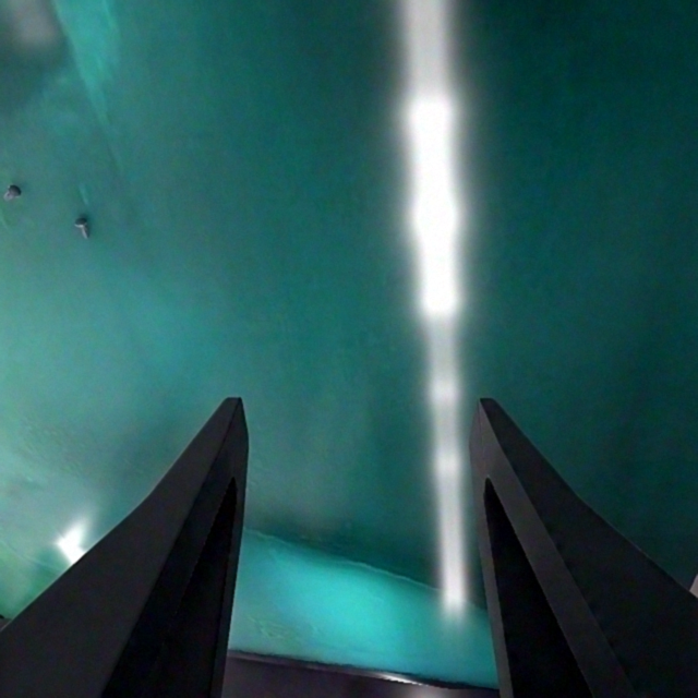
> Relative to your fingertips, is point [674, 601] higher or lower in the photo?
lower
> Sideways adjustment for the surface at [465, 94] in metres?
right: 0.028 m
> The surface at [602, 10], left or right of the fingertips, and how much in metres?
right: 0.055 m
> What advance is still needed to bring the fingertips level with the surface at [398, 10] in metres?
0.082 m
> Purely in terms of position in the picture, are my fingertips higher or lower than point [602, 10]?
lower
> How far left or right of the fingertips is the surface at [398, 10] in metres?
right: 0.010 m
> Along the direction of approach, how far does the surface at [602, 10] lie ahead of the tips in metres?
0.074 m
